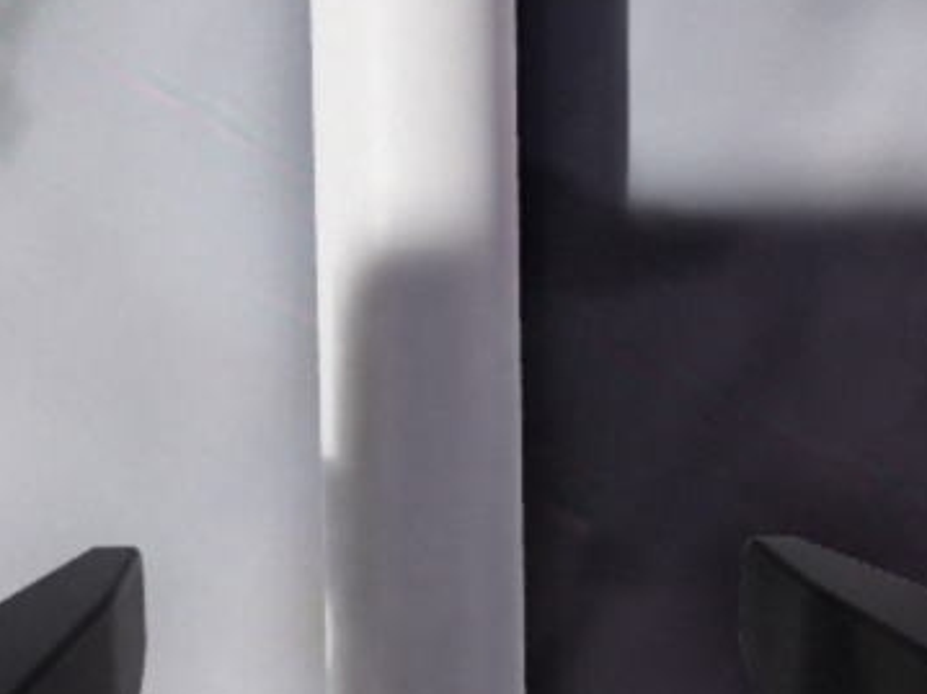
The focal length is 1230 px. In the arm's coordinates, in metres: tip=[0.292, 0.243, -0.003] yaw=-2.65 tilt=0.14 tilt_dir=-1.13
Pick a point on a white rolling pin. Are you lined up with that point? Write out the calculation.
White rolling pin: at (380, 29)
Spot straight below the gripper: (433, 570)
Offset right in the picture ≈ -0.004 m
Offset up in the picture ≈ 0.050 m
Picture right, in the arm's axes = (cos(yaw), sin(yaw)) = (cos(-2.65), sin(-2.65)) = (-0.882, -0.472)
Picture up, in the arm's axes = (-sin(yaw), cos(yaw)) = (0.472, -0.882)
Move = offset right × picture right + offset up × picture up = -0.004 × (-0.882, -0.472) + 0.050 × (0.472, -0.882) = (0.027, -0.042) m
Target = tip + move = (0.292, 0.243) + (0.027, -0.042) = (0.319, 0.201) m
Length of the move = √(0.027² + (-0.042)²) = 0.050 m
Lined up (within 0.02 m)? 0.050 ≥ 0.02, so no
